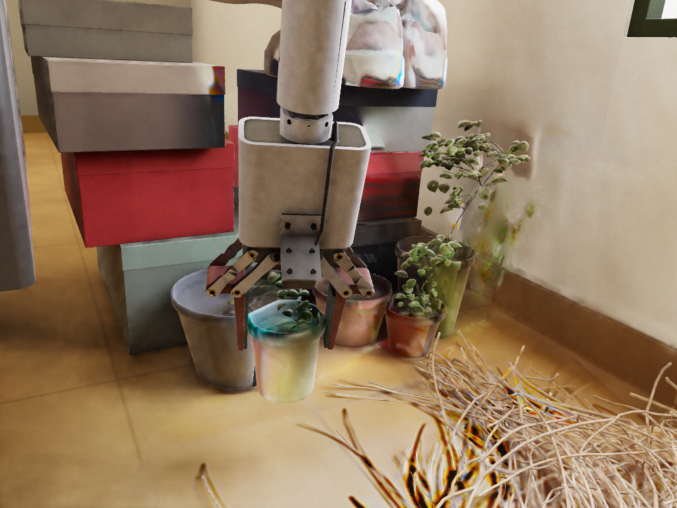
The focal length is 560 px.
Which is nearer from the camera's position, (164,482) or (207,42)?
(164,482)

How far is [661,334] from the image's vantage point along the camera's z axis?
0.669 metres

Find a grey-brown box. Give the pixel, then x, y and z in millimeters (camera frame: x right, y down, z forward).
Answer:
(169,117), at (-181, -146, 601)

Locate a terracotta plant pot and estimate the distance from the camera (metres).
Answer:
(416, 317), 0.686 metres

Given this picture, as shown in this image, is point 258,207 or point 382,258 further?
point 382,258

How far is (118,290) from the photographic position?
71.2 centimetres

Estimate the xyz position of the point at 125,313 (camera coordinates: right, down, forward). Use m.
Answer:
(-0.257, 0.072, 0.678)

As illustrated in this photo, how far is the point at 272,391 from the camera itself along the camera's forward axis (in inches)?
18.75

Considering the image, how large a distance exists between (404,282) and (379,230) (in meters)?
0.090

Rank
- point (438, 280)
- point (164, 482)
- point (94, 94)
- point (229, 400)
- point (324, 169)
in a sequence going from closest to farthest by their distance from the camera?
1. point (324, 169)
2. point (164, 482)
3. point (94, 94)
4. point (229, 400)
5. point (438, 280)

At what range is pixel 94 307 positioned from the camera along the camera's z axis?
2.635 ft

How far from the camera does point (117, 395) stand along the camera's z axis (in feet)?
2.003

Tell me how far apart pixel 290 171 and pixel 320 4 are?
10.3 centimetres

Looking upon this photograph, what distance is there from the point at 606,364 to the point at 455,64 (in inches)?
20.61

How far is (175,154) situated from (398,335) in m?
0.346

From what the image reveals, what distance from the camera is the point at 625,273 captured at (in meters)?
0.702

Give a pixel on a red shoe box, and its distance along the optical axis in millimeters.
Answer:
(193,198), 672 millimeters

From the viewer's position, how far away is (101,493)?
1.570ft

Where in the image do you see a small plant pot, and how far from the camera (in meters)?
(293, 326), 0.477 meters

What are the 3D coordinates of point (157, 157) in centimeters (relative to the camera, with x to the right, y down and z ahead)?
(-20.5, -10.8, 63.4)

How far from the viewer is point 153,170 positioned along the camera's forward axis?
2.089ft
